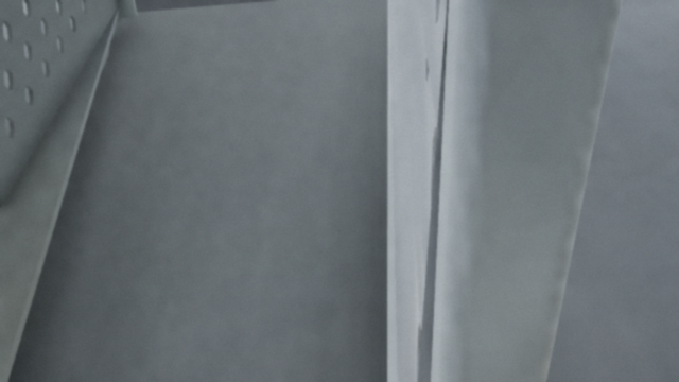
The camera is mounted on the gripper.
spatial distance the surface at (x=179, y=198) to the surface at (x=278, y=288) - 7.1cm.
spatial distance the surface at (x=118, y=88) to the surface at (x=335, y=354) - 22.6cm.
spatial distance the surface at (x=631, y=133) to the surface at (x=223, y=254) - 15.7cm.
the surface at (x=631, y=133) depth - 22.8cm.
